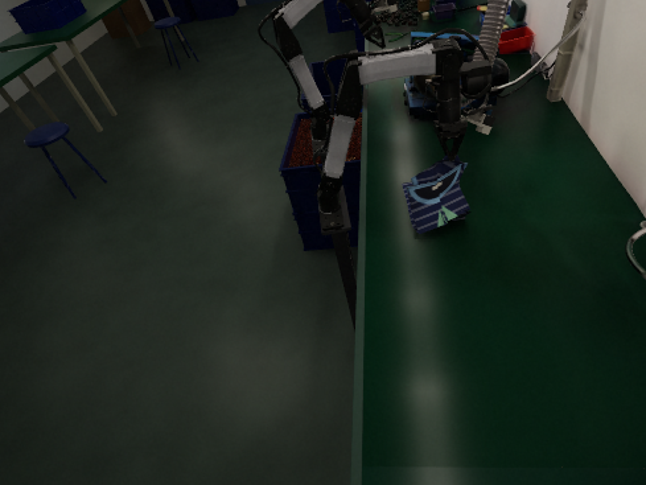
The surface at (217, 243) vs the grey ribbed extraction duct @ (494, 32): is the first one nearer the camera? No
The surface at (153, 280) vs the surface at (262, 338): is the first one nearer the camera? No
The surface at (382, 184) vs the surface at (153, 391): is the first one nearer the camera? Yes
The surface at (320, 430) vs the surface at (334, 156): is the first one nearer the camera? No
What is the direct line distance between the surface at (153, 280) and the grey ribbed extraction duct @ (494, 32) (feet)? Approximately 6.9 feet
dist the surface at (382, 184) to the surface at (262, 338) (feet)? Approximately 3.3 feet
